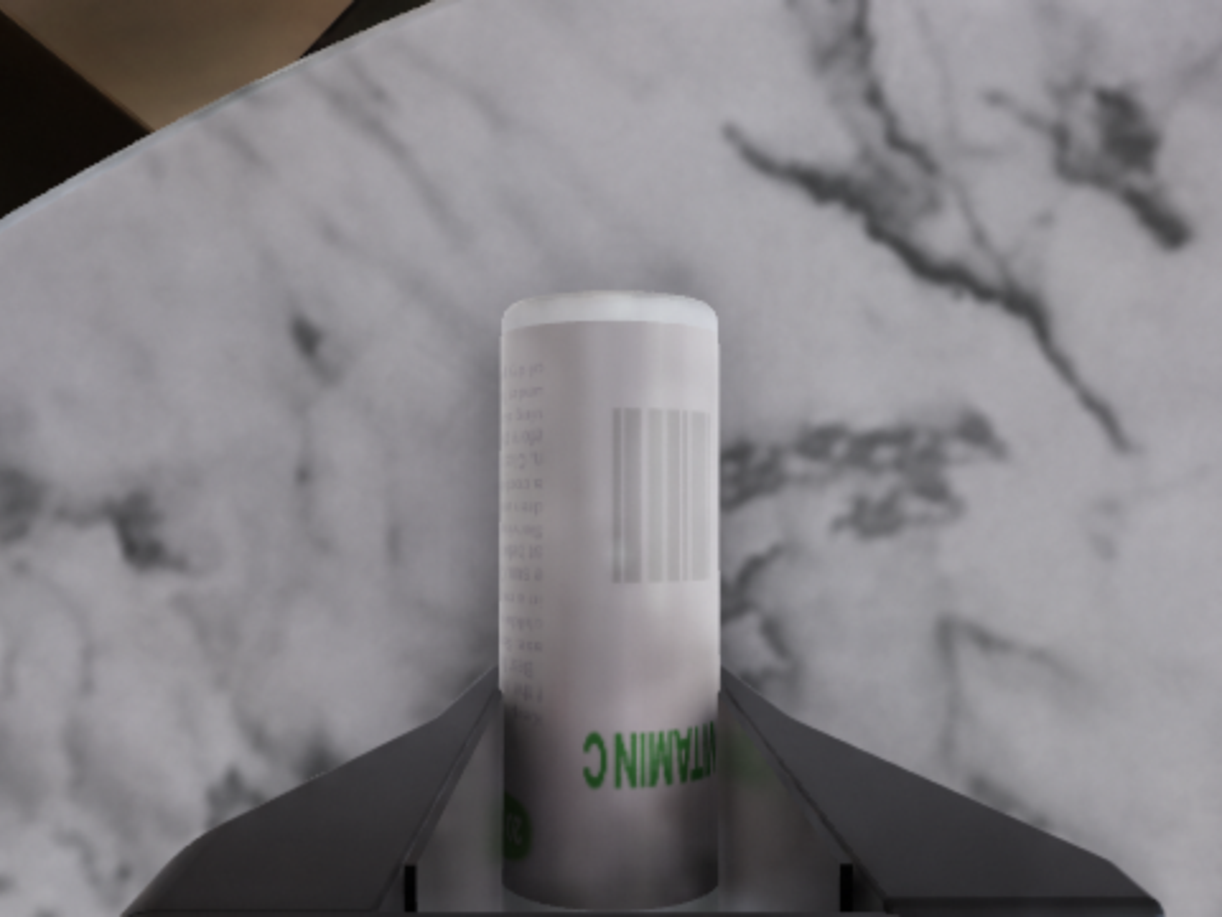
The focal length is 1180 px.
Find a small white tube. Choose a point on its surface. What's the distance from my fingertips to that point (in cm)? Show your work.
Where the fingertips would meet: pixel (615, 711), depth ≈ 16.3 cm
Small white tube: pixel (614, 785), depth ≈ 13.7 cm
Ahead = object depth − fingertip depth = 13.7 − 16.3 = -2.6 cm
Right of the fingertips ≈ -0.1 cm
Down from the fingertips ≈ 0.3 cm
Distance = √(ahead² + right² + down²) = √((-2.6)² + (-0.1)² + 0.3²) = 2.6 cm
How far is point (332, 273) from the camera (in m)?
0.182
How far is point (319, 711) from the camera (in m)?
0.181
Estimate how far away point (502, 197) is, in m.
0.182
